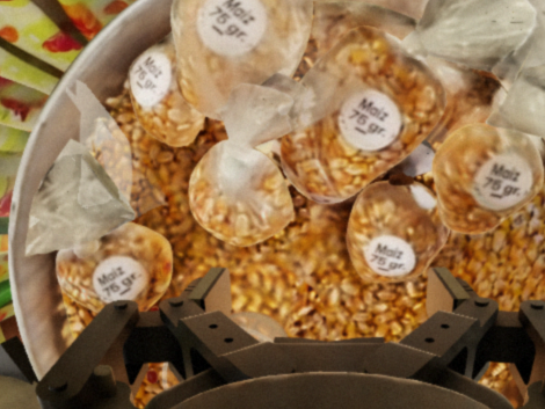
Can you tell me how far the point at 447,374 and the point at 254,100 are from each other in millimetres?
143

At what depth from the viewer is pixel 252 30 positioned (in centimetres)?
16.9

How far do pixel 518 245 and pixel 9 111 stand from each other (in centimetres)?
59.0

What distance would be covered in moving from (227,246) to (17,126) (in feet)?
1.42

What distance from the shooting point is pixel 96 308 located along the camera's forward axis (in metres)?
0.23

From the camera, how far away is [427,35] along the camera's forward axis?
0.17 metres

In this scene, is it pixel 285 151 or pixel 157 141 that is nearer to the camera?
pixel 285 151

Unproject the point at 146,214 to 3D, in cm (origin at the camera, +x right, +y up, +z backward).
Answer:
(-8.4, -0.8, -26.7)

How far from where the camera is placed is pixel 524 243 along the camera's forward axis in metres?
0.25

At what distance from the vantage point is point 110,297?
0.731 feet

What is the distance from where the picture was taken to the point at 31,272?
228mm

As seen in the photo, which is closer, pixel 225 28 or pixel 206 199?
pixel 225 28

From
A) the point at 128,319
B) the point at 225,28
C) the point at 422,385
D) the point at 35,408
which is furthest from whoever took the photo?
the point at 35,408

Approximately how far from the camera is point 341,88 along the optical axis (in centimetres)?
19.1

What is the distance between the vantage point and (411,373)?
7.6 centimetres

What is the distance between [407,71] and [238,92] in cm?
8.2

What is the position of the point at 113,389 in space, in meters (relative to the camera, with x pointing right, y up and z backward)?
(-0.041, -0.047, -0.092)
